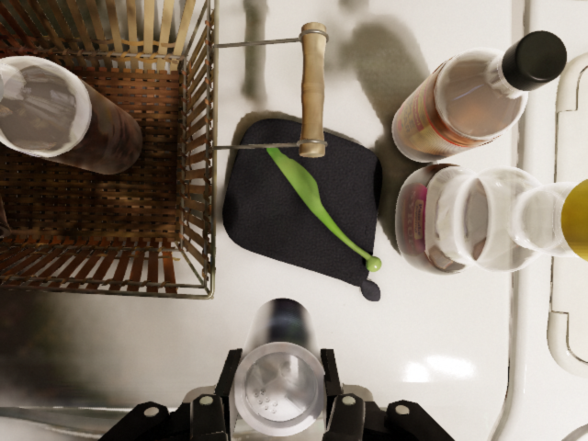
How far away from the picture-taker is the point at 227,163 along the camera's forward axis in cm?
40.3

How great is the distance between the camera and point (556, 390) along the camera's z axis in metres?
0.405

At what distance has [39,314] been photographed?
400 millimetres

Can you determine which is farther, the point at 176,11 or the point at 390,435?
the point at 176,11

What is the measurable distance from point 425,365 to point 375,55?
319mm

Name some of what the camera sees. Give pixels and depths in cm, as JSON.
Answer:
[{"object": "basket", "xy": [314, 91], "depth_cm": 28.6}, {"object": "syrup bottle", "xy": [441, 220], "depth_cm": 29.7}, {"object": "brown container", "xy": [44, 101], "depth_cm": 24.8}, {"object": "dark cloth", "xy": [279, 223], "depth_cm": 39.4}, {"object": "pepper shaker", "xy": [287, 401], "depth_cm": 17.3}, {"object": "green utensil", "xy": [306, 194], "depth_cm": 38.4}]

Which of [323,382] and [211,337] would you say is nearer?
[323,382]

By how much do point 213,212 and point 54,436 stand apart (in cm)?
33.4

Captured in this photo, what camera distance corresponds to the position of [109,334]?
1.317 feet

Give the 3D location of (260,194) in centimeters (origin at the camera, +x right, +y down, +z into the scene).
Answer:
(-3.3, -2.6, 39.0)

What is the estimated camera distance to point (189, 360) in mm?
403

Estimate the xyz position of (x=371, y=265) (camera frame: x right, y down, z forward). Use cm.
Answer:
(7.5, 4.4, 38.6)

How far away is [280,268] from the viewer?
1.327 ft

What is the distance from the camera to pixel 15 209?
0.393m

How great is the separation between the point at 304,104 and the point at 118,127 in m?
0.160

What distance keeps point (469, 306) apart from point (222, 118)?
31.5cm

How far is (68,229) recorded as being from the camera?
40.0 centimetres

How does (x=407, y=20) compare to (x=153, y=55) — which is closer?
(x=153, y=55)
